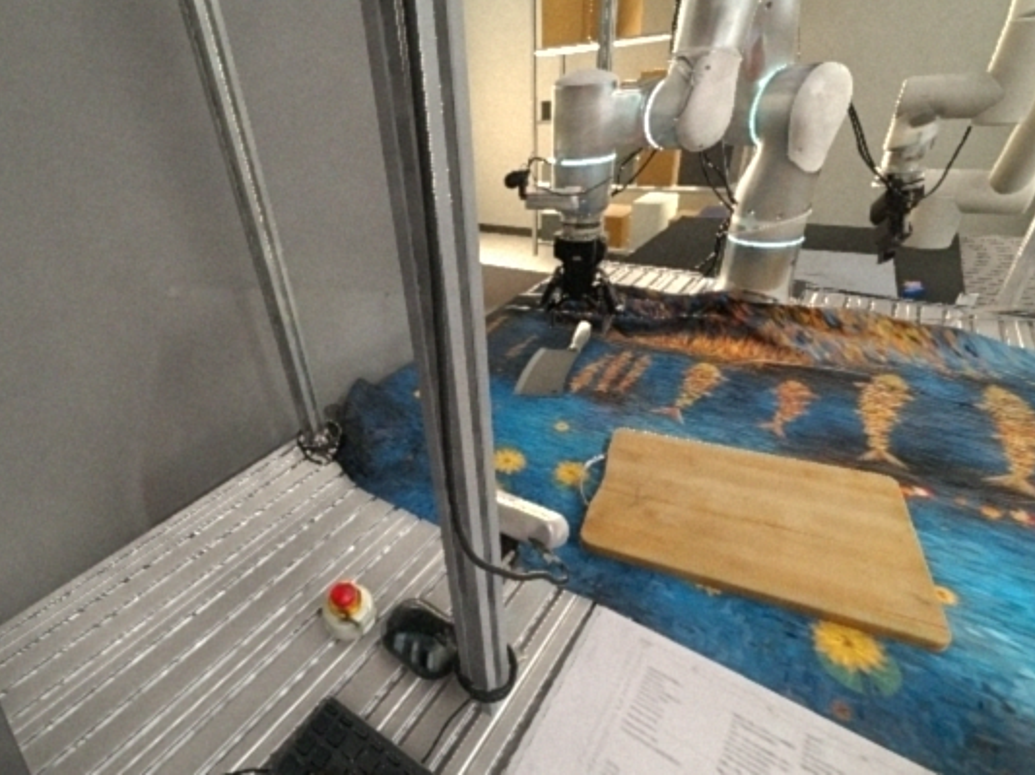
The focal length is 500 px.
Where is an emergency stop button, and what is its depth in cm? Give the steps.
Pixel: (354, 614)
Opposite edges: (339, 582), (357, 636)
Span in the image = sqrt((357 - 339)^2 + (636 - 582)^2) = 57 px
Actual span ≈ 5.6 cm
Depth = focal length * actual span / span in the image = 500 * 5.6 / 57 = 49.1 cm
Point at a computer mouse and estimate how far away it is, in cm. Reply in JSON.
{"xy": [416, 618], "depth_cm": 49.7}
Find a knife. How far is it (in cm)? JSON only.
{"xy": [556, 362], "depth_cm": 96.4}
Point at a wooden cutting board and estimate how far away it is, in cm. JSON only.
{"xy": [773, 519], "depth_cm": 58.1}
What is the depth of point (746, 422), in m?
0.764
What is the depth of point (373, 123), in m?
0.839
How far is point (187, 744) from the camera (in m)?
0.451
